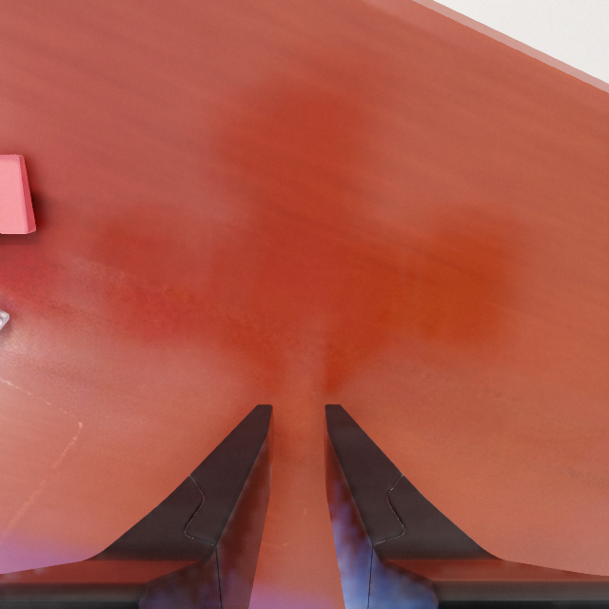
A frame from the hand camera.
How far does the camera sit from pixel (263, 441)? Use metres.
I'd say 0.095 m.

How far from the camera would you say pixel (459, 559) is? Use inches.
Roughly 2.4 in.

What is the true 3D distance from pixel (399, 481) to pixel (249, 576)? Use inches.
It comes to 1.4 in.

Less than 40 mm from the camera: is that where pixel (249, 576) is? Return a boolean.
False

